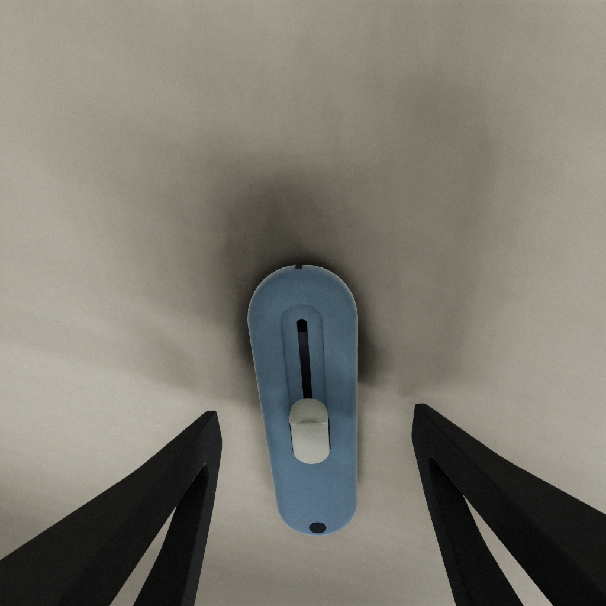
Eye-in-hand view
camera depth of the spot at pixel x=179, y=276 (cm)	10.0
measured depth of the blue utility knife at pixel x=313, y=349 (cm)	9.5
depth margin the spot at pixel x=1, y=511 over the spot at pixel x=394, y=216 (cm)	5.6
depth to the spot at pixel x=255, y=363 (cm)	9.9
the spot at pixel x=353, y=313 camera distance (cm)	9.1
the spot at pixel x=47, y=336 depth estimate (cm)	11.0
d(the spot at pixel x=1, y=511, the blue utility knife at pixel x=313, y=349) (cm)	16.1
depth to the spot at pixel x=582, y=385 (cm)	11.3
